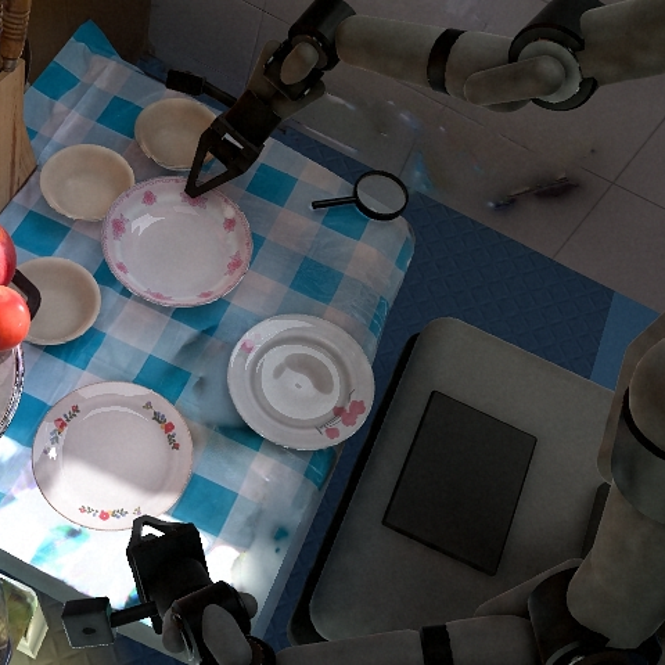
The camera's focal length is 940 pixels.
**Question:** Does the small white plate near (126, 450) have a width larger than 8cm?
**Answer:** yes

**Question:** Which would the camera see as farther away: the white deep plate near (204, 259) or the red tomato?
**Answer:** the white deep plate

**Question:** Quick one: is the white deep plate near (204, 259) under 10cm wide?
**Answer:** no

